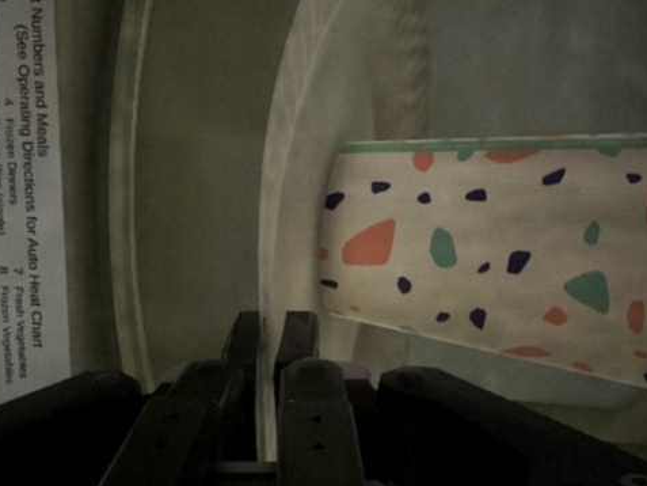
1. What's the distance from my viewpoint to the spot at pixel 567,30 in mm?
Estimated at 463 millimeters.
2. Can you tell how far the speckled paper cup at pixel 518,245 is from the camera in mm?
I'd say 259 millimeters.
3. Find the distance between the spot at pixel 524,448 and the camera. Answer in mm.
135 millimeters or so.
4. Tell me the distance from the camera to the spot at pixel 187,140. Answer in mm.
It's roughly 281 millimeters from the lens.
5. Which lies at a shorter distance from the camera: the spot at pixel 475,259 or the spot at pixel 338,462?
The spot at pixel 338,462 is closest.
